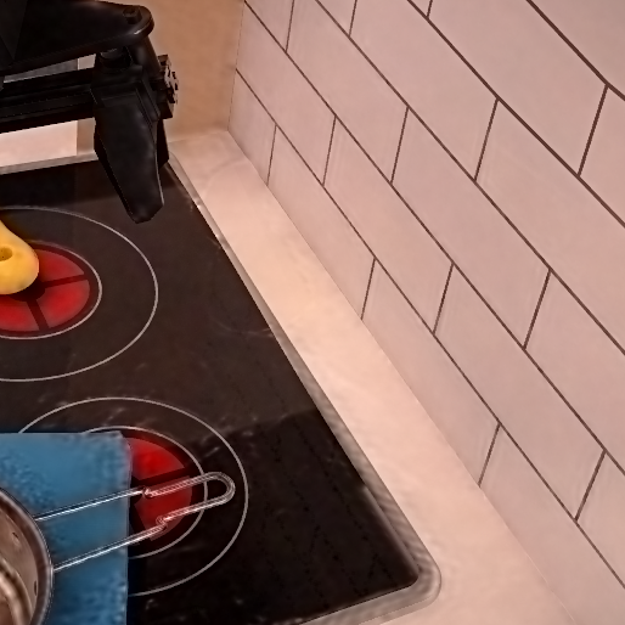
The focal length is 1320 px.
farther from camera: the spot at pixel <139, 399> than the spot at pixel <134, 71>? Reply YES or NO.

YES.

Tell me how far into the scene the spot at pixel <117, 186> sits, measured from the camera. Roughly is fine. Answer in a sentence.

Along the camera's viewing axis, the spot at pixel <117, 186> is 39 cm out.

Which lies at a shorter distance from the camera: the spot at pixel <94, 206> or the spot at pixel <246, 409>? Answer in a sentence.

Comparing the spot at pixel <94, 206> and the spot at pixel <246, 409>, the smaller distance from the camera belongs to the spot at pixel <246, 409>.

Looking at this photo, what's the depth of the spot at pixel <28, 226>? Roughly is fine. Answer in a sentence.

In camera coordinates, the spot at pixel <28, 226> has a depth of 58 cm.

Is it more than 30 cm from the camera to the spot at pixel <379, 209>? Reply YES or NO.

YES.

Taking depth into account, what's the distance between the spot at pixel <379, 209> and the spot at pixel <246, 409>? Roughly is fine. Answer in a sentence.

Between the spot at pixel <379, 209> and the spot at pixel <246, 409>, the distance is 10 cm.

